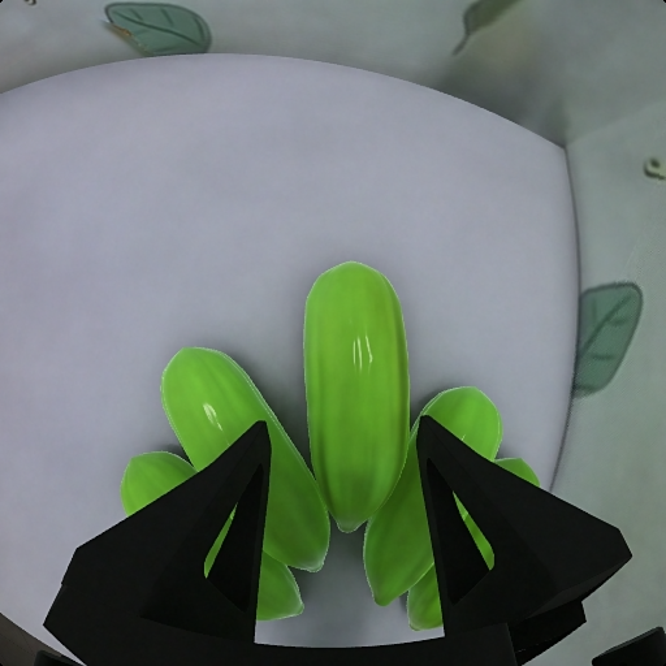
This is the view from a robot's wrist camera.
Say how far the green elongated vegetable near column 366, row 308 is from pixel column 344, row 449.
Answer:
2.3 in
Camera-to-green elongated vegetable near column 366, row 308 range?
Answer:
Its depth is about 5.1 in.
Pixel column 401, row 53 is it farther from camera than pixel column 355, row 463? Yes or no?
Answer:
Yes.
